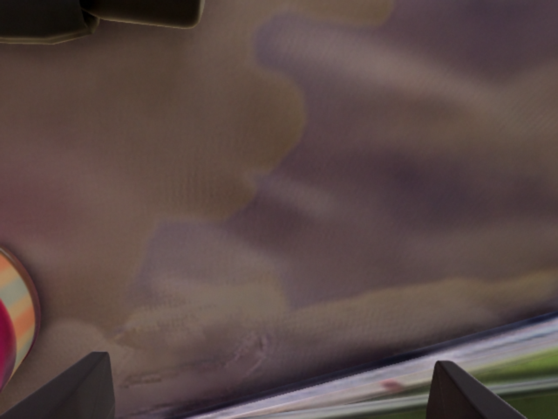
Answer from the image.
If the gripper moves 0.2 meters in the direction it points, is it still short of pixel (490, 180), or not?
no
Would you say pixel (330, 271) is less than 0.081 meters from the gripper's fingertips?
no
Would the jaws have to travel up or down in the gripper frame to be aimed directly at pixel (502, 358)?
down
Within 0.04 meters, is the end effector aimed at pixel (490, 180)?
no
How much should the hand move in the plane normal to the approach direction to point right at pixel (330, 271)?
right: 0.023 meters and down: 0.069 meters
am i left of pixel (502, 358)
yes
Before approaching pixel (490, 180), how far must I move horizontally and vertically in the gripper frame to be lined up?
right: 0.090 meters and down: 0.029 meters
